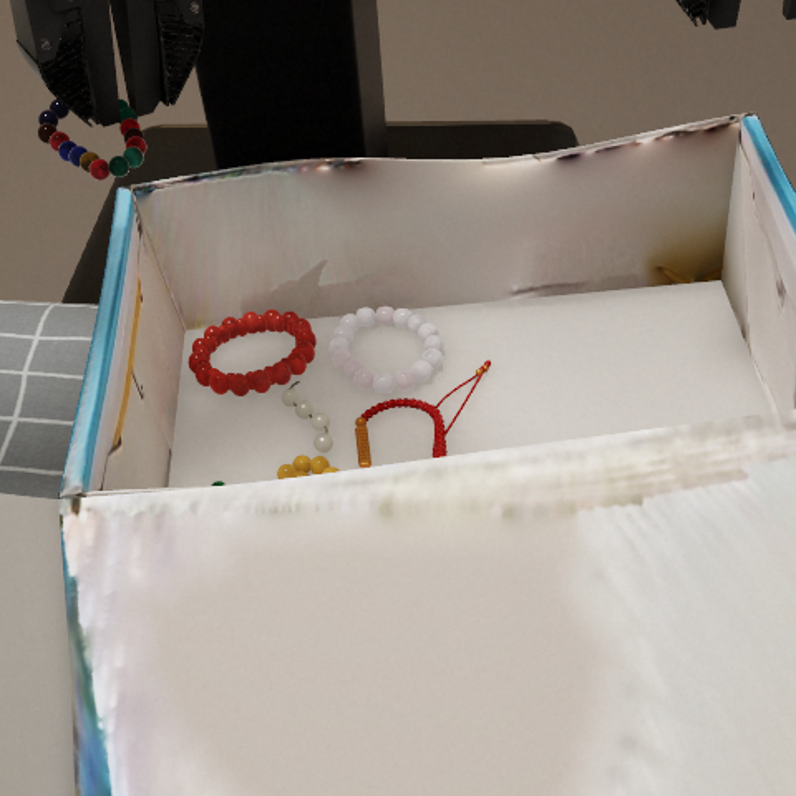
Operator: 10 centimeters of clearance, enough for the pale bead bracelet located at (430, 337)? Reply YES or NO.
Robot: YES.
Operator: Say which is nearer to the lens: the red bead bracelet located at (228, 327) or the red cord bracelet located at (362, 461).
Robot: The red cord bracelet.
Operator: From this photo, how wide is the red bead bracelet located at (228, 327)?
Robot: 8 centimeters.
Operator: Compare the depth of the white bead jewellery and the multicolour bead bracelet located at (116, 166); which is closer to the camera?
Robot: The multicolour bead bracelet.
